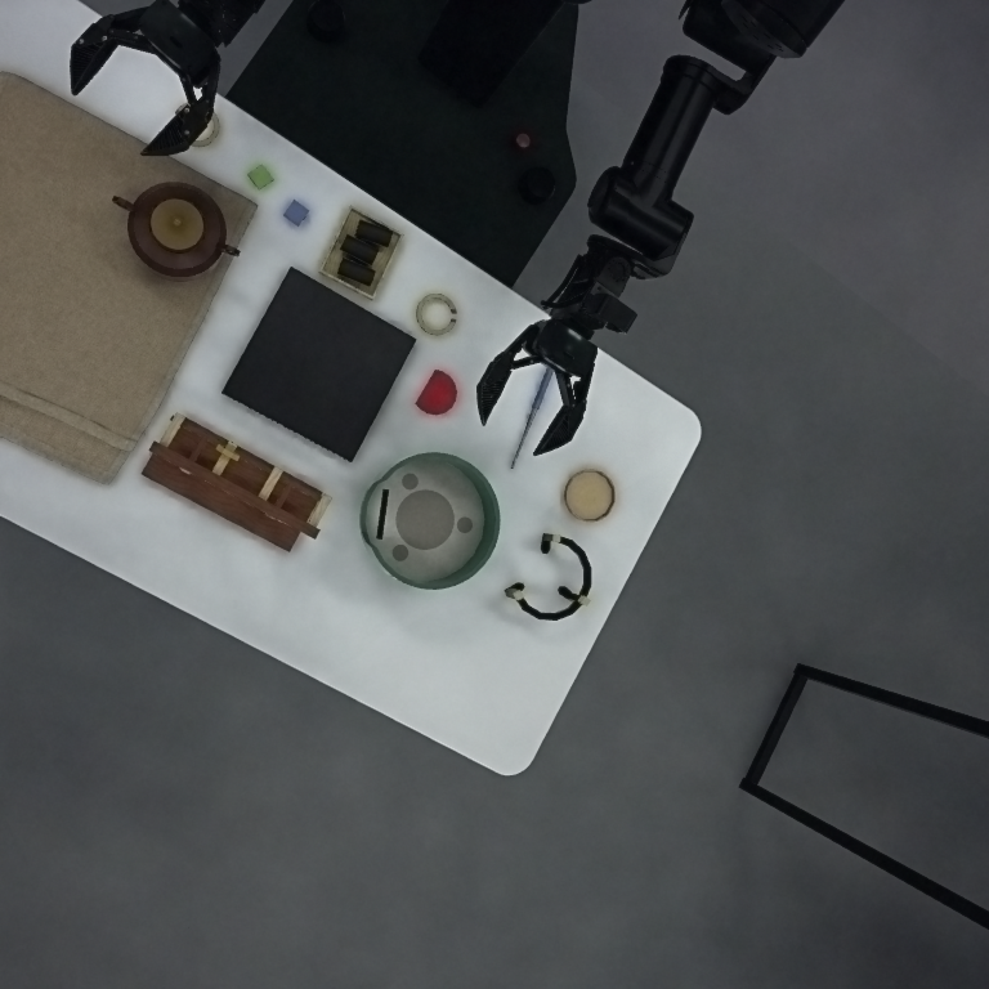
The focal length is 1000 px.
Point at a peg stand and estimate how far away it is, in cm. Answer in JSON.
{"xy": [282, 502], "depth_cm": 125.2}
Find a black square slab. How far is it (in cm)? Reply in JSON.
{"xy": [348, 358], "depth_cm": 132.5}
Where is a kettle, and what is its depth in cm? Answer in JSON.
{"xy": [173, 218], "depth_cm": 118.1}
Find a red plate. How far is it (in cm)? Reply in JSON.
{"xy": [428, 402], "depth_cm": 136.4}
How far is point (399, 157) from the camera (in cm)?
182.0
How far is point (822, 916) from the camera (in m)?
2.491
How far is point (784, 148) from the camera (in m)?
2.423
